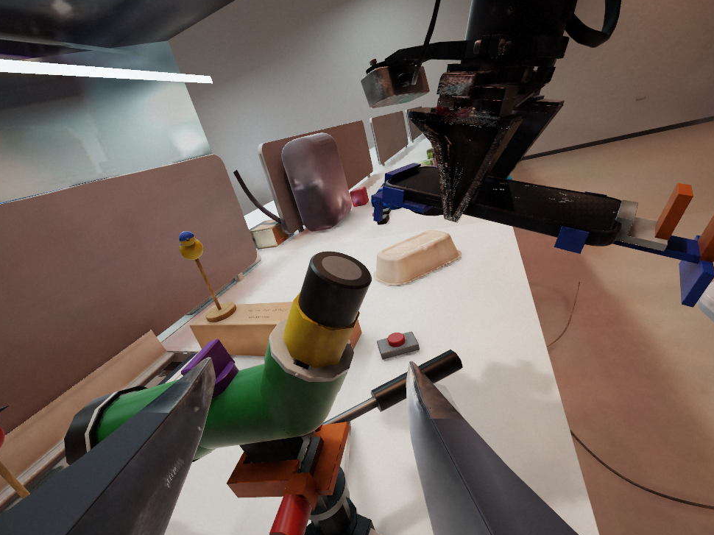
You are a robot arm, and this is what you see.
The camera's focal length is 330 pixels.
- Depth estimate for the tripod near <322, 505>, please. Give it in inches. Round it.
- The tripod near <322, 505> sits about 8 inches away.
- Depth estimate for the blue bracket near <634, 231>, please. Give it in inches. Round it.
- The blue bracket near <634, 231> sits about 9 inches away.
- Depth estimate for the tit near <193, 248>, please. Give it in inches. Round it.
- The tit near <193, 248> sits about 20 inches away.
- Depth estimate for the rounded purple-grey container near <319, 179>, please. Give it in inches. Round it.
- The rounded purple-grey container near <319, 179> sits about 43 inches away.
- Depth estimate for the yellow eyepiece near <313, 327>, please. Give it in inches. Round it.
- The yellow eyepiece near <313, 327> sits about 5 inches away.
